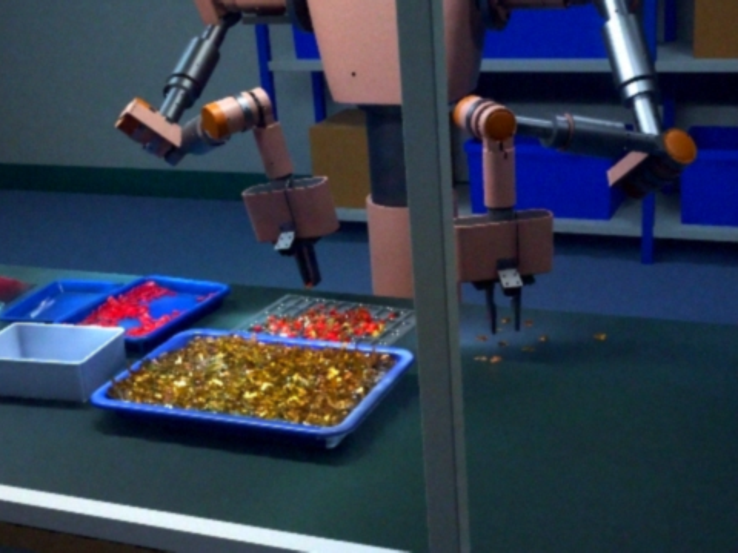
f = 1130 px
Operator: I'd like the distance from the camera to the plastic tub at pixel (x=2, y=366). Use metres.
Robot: Approx. 1.59 metres.
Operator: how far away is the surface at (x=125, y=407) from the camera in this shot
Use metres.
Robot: Approx. 1.46 metres.
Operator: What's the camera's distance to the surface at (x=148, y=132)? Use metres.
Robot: Approx. 1.96 metres.
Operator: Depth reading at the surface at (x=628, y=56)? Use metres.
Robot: Approx. 1.75 metres.
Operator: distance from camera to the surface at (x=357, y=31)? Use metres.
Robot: Approx. 2.00 metres.
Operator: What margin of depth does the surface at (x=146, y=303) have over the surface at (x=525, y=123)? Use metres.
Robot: Approx. 0.32 metres.
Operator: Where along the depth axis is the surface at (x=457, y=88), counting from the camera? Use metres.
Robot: Approx. 2.01 metres.
